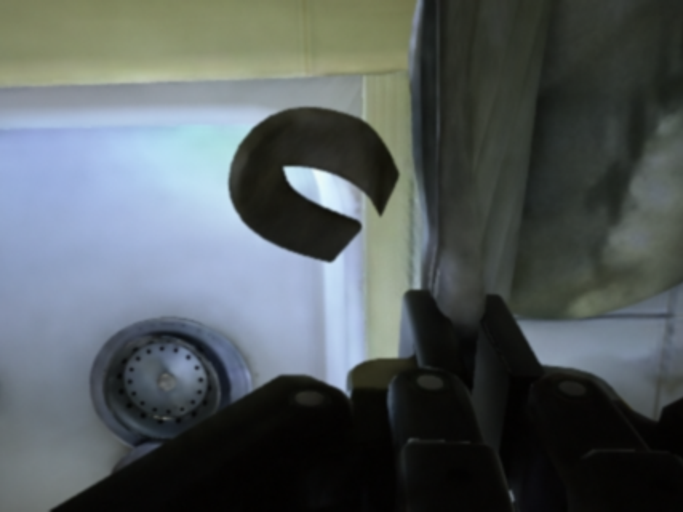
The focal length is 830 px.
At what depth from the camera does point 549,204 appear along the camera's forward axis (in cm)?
33.4

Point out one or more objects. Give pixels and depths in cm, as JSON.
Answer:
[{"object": "sink drain strainer", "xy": [135, 394], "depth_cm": 60.4}]

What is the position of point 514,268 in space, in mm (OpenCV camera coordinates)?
(72, 5, 346)

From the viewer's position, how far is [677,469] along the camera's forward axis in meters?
0.099

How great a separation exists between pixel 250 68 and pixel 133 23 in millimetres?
48

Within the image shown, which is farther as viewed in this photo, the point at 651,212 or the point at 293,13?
the point at 651,212

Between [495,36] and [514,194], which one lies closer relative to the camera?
[495,36]

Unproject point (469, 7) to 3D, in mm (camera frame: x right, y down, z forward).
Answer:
(25, -48, 162)

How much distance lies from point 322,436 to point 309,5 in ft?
0.777

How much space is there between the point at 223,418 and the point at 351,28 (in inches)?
9.35

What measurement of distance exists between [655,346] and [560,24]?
15.6cm

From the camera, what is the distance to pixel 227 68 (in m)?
0.327

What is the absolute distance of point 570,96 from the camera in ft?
1.032

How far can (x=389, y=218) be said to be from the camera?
1.157 feet

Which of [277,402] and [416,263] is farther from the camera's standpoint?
[416,263]

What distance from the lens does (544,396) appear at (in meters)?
0.122

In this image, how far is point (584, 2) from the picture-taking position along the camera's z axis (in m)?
0.296

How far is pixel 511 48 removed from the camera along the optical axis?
0.223 metres
